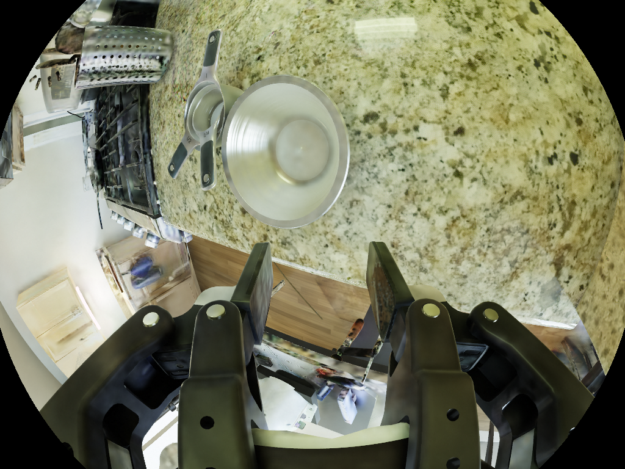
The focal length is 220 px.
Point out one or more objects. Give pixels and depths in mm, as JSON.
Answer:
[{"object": "stove grate", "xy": [142, 132], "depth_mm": 356}, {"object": "silver utensil holder", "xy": [155, 61], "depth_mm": 246}, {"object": "metal measuring cup", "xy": [173, 167], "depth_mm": 248}, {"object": "silver metal bowl", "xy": [276, 179], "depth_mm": 242}]

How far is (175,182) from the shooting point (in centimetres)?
36.9

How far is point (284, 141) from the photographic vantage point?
0.227 m

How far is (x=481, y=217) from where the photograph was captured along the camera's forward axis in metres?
0.159

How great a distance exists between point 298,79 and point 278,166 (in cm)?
11.0

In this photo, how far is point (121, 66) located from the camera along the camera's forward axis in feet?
0.651

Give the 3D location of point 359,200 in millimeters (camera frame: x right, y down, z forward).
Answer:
(46, -33, 213)

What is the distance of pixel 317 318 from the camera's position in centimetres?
165.8

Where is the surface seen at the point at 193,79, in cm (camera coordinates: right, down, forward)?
(-18.7, -24.4, 25.9)

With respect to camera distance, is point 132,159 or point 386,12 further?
point 132,159

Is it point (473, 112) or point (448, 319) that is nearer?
point (448, 319)

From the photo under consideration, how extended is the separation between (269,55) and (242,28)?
0.247 feet

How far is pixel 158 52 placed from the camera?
0.237m

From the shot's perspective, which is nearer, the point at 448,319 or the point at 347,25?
the point at 448,319

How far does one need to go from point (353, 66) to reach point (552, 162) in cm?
20.1

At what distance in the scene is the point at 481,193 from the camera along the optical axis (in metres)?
0.153

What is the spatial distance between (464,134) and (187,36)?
1.413 ft

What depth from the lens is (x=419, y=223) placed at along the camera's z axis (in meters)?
0.192
